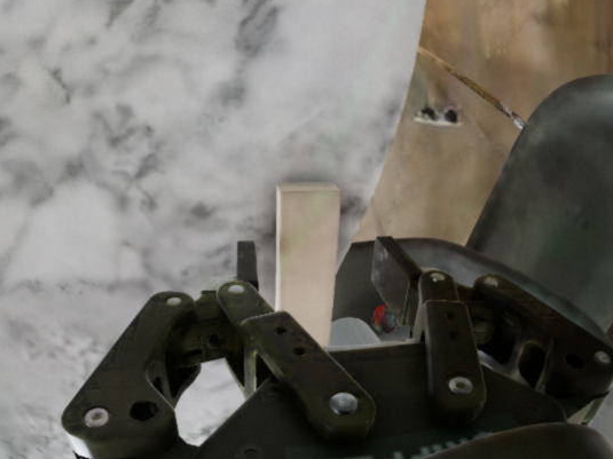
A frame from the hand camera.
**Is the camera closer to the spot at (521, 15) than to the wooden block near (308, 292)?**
no

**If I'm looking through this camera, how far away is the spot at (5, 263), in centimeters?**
16.2 centimeters

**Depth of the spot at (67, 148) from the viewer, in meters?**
0.151 meters

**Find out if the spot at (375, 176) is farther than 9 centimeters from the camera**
yes

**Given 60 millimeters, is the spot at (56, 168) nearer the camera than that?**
no

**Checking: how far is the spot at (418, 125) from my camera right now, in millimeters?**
946 millimeters

